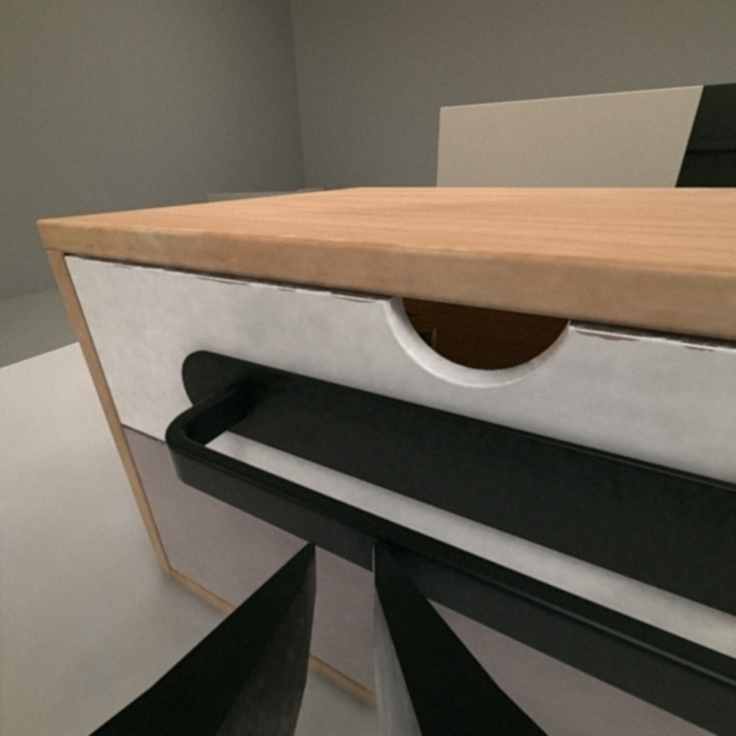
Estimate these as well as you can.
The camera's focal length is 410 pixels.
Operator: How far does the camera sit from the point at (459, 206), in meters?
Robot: 0.176 meters.
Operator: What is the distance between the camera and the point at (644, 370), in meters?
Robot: 0.077 meters.
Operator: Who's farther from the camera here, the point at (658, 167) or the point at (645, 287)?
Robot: The point at (658, 167).
